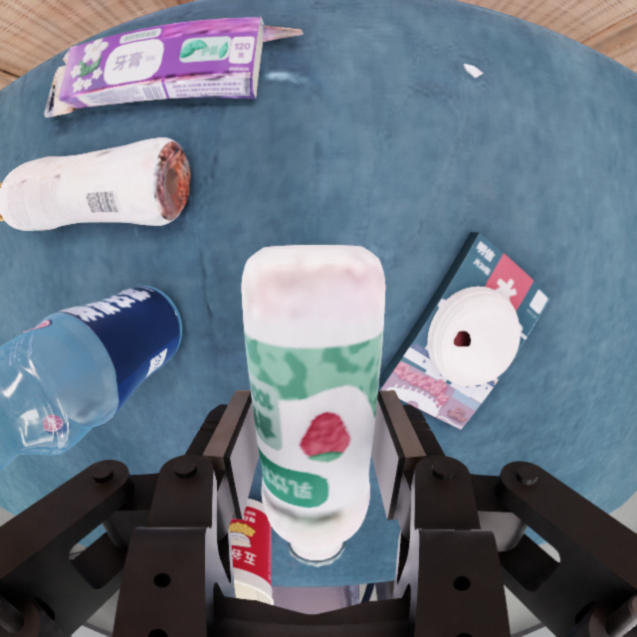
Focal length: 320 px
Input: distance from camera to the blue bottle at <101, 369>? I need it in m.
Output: 0.141
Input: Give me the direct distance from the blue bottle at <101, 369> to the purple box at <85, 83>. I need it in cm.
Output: 24.1
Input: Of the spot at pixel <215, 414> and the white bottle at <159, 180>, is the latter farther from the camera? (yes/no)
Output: Yes
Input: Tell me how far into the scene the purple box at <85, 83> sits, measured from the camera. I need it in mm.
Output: 170
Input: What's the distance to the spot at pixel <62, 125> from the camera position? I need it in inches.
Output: 8.2
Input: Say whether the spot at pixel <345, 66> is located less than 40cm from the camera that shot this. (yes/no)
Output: Yes
